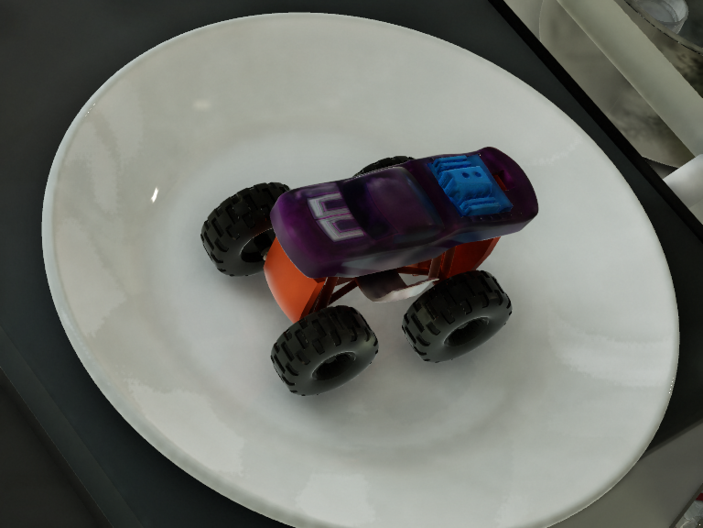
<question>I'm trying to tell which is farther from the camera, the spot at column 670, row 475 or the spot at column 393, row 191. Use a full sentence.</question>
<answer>Of the spot at column 670, row 475 and the spot at column 393, row 191, the camera is farther from the spot at column 670, row 475.</answer>
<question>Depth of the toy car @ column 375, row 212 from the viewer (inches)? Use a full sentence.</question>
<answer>The camera is separated from the toy car @ column 375, row 212 by 18.8 inches.</answer>
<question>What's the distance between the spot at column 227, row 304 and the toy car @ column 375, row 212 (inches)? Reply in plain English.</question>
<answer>Straight-line distance, the spot at column 227, row 304 to the toy car @ column 375, row 212: 2.1 inches.</answer>
